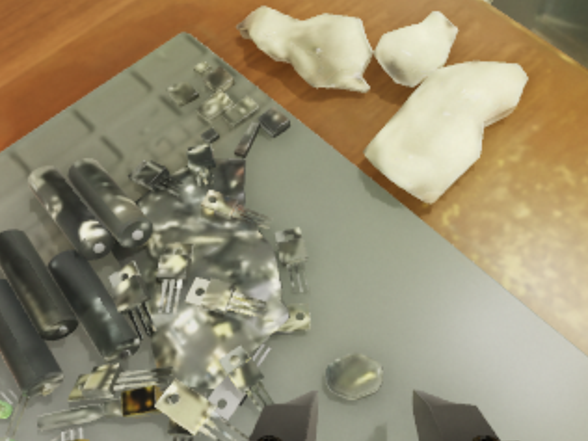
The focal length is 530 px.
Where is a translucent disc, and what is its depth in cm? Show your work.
Pixel: (343, 380)
Edges: (326, 376), (382, 376)
Span in the image = 382 - 326 = 56 px
Actual span ≈ 2.0 cm
Distance from the camera = focal length * actual span / span in the image = 530 * 2.0 / 56 = 18.9 cm
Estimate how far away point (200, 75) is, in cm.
24.6
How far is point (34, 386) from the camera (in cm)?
17.9
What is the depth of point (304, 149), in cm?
23.2
